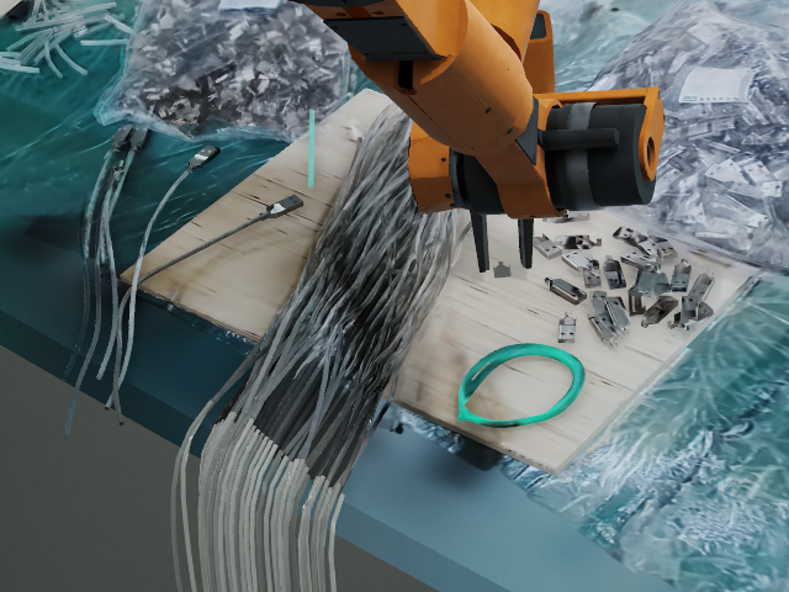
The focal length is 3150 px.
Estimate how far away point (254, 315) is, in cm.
230.4
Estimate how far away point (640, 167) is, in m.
1.83
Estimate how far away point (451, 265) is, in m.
2.33
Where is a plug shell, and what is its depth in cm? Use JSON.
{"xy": [619, 281], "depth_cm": 229.8}
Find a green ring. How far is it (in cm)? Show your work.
Pixel: (575, 387)
Edge pixels: (461, 385), (583, 385)
Span in the image = 583 - 461 = 122 px
Actual span ~ 8.5 cm
Distance from the camera = focal length * actual span / span in the image = 3150 * 8.5 / 122 = 219.5 cm
